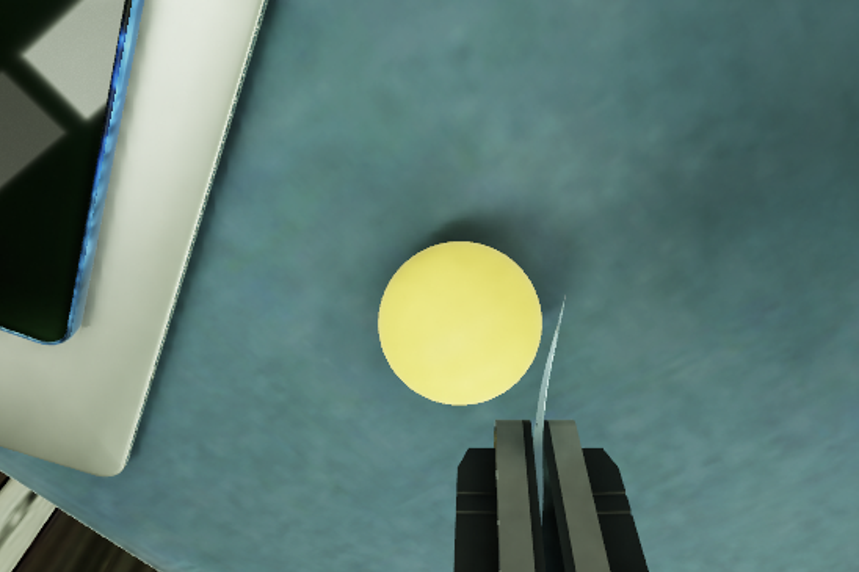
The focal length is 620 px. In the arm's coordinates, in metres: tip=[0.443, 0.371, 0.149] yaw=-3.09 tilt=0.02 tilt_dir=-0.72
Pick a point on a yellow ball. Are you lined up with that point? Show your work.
Yellow ball: at (458, 306)
Spot straight below the gripper: (515, 286)
Offset right in the picture ≈ -0.016 m
Offset up in the picture ≈ 0.000 m
Picture right, in the arm's axes = (cos(yaw), sin(yaw)) = (cos(-3.09), sin(-3.09)) = (-0.999, -0.052)
Picture up, in the arm's axes = (-sin(yaw), cos(yaw)) = (0.052, -0.999)
Move = offset right × picture right + offset up × picture up = -0.016 × (-0.999, -0.052) + 0.000 × (0.052, -0.999) = (0.016, 0.001) m
Target = tip + move = (0.443, 0.371) + (0.016, 0.001) = (0.459, 0.372) m
Length of the move = √(0.016² + 0.001²) = 0.016 m
Lined up (within 0.02 m)? 0.016 < 0.02, so yes
